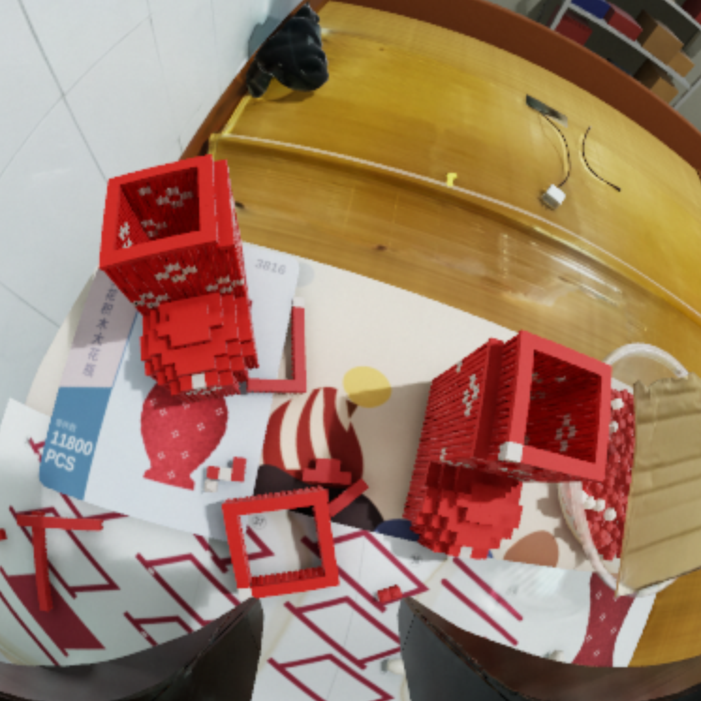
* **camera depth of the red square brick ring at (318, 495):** 19.1 cm
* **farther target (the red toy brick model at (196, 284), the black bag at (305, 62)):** the black bag
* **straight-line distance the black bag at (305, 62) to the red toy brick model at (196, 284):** 83.7 cm
